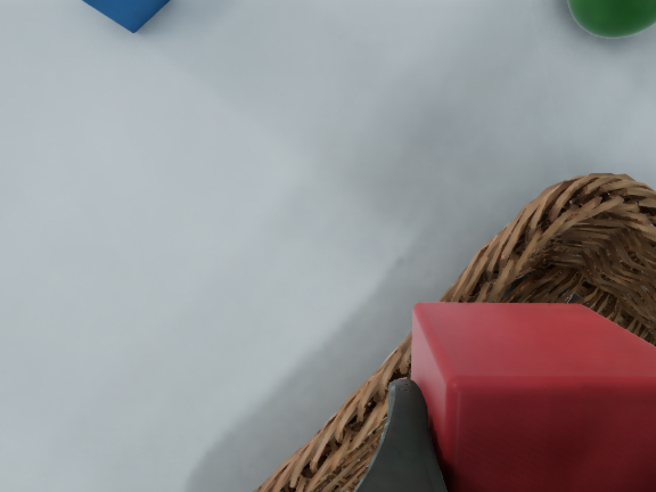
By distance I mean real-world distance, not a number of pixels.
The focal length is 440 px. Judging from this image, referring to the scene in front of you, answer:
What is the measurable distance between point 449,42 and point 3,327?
0.866 feet

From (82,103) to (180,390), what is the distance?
0.150 metres

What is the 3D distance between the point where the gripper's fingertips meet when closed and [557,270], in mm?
108

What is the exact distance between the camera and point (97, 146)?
0.221m

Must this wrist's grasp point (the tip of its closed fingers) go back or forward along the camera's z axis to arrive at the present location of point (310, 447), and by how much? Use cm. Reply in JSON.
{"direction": "forward", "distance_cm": 5.5}

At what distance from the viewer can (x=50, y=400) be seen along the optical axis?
0.243 metres

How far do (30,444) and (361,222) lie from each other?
0.213 metres

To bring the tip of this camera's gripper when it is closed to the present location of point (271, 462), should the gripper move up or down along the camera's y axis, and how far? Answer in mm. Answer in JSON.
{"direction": "down", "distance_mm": 75}

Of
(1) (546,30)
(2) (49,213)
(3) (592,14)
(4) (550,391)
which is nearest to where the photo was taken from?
(4) (550,391)

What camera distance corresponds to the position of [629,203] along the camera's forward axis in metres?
0.150

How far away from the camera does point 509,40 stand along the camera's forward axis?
20.0 centimetres

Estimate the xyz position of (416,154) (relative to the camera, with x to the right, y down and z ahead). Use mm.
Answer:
(44, -45, 211)

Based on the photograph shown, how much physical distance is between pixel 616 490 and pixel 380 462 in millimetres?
44

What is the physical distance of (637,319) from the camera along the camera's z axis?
0.645 feet

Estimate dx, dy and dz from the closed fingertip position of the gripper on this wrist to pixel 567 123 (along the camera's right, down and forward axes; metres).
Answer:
(0.069, -0.103, 0.091)

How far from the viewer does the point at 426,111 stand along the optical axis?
20.7 cm

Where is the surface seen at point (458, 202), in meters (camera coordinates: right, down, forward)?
(0.065, -0.022, 0.213)

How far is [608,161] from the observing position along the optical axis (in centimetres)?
20.5

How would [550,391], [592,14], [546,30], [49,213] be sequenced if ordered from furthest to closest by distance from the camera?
[49,213]
[546,30]
[592,14]
[550,391]

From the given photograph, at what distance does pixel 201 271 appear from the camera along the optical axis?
22.7 centimetres

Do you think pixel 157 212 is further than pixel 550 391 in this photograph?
Yes

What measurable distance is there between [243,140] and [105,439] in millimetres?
175

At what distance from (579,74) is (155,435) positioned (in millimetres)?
284

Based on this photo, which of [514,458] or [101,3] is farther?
[101,3]

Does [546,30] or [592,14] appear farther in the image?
[546,30]

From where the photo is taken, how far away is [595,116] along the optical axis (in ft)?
0.664

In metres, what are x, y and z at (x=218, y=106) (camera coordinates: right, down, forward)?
(-0.052, -0.067, 0.214)
